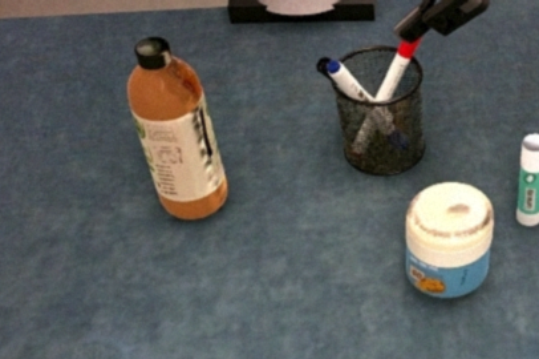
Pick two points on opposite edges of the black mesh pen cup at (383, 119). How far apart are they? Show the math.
True size ≈ 8.1 cm
Edges: (341, 127), (422, 112)
Size in the image = √((422 - 341)² + (127 - 112)²) = 82 px
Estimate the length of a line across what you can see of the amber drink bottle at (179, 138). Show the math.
True size ≈ 6.5 cm
Edges: (143, 148), (212, 130)
Size in the image = √((212 - 143)² + (148 - 130)²) = 71 px
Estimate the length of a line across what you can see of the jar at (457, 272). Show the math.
True size ≈ 7.3 cm
Edges: (406, 270), (487, 274)
Size in the image = √((487 - 406)² + (274 - 270)²) = 81 px
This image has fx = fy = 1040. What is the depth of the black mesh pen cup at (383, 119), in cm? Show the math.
Distance from the camera = focal length · true size / size in the image = 1040 · 8.1 / 82 = 102.7 cm
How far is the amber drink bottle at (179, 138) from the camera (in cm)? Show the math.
Distance from the camera = focal length · true size / size in the image = 1040 · 6.5 / 71 = 95.2 cm
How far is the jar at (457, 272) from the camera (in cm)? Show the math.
Distance from the camera = focal length · true size / size in the image = 1040 · 7.3 / 81 = 93.7 cm
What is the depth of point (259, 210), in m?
1.025
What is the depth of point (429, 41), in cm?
118.8
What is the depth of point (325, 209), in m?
1.022
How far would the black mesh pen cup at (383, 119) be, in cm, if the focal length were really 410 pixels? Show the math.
Distance from the camera = focal length · true size / size in the image = 410 · 8.1 / 82 = 40.5 cm
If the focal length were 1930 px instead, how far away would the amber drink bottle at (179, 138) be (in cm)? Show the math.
Distance from the camera = focal length · true size / size in the image = 1930 · 6.5 / 71 = 176.7 cm
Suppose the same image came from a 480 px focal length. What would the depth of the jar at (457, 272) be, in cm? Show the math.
Distance from the camera = focal length · true size / size in the image = 480 · 7.3 / 81 = 43.3 cm
